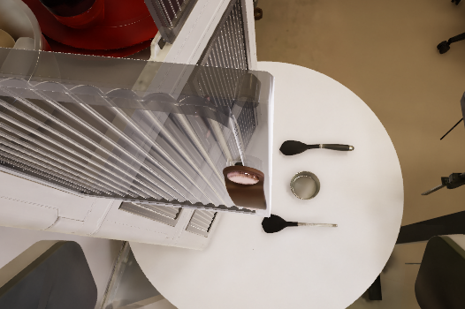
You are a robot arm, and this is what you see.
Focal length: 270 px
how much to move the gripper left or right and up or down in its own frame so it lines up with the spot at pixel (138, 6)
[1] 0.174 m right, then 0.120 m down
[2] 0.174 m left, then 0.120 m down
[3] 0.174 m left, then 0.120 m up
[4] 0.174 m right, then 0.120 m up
[3]
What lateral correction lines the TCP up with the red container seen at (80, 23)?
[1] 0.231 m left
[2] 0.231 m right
[1]
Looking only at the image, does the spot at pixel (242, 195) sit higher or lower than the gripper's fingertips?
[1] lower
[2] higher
[2]
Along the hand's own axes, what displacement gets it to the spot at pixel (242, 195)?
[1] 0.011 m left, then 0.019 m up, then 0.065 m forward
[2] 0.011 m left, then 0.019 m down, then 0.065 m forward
[2]
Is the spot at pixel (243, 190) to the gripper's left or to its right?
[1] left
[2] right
[1]
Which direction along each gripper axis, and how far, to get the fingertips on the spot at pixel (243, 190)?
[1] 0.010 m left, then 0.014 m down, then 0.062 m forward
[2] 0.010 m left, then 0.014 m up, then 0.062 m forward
[1]
